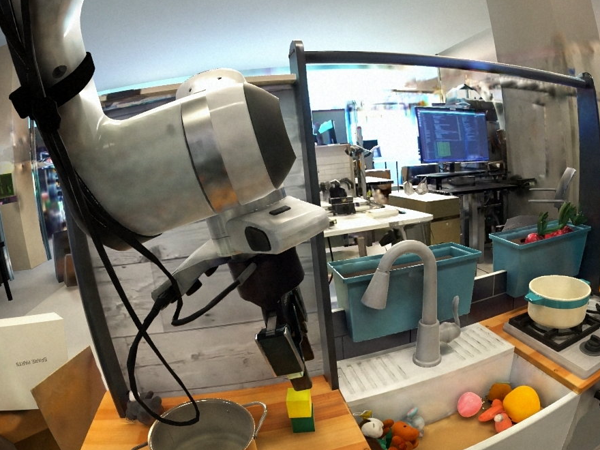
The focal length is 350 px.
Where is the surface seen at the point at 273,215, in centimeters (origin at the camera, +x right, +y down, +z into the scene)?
(-2.4, -0.9, 31.2)

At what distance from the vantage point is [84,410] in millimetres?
869

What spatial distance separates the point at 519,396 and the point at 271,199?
48.2 cm

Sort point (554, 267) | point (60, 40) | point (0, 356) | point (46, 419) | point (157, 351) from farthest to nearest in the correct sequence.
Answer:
point (0, 356), point (46, 419), point (554, 267), point (157, 351), point (60, 40)

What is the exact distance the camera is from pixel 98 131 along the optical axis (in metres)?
0.213

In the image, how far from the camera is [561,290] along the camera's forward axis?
0.554 metres

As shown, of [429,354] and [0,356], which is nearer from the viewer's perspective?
[429,354]

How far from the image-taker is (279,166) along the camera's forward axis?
0.796ft

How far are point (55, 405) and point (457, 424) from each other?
1.025 meters

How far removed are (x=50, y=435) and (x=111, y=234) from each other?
1078mm

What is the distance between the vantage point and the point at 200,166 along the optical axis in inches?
8.69

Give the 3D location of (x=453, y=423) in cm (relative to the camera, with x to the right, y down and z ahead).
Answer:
(25.7, 33.9, 49.7)

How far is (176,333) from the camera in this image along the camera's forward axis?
491 mm

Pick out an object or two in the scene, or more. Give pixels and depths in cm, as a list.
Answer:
- yellow cube (297, 406): 40.3 cm
- tap spout (378, 293): 49.0 cm
- chair (558, 201): 147.6 cm
- orange plush toy (403, 448): 42.4 cm
- white pot (546, 294): 57.2 cm

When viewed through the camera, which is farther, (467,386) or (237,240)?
(467,386)

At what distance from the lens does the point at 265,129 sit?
0.740 feet

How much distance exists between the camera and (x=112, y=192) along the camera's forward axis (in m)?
0.216

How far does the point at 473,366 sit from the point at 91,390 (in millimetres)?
1093
